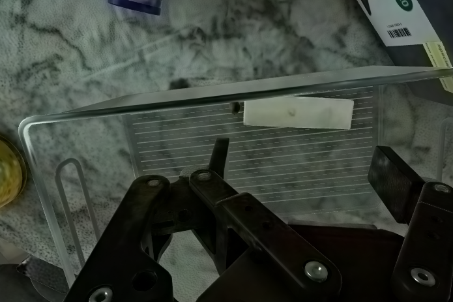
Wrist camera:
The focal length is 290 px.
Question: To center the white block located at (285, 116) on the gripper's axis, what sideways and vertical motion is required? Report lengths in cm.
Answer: 0.5 cm to the right; 1.4 cm down

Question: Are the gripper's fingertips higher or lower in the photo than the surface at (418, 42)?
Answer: lower

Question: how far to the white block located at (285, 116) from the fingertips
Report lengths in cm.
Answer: 9.5 cm

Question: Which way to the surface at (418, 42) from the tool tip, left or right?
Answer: right

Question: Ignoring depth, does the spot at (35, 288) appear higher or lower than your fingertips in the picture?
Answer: lower

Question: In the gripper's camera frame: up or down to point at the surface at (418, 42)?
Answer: up

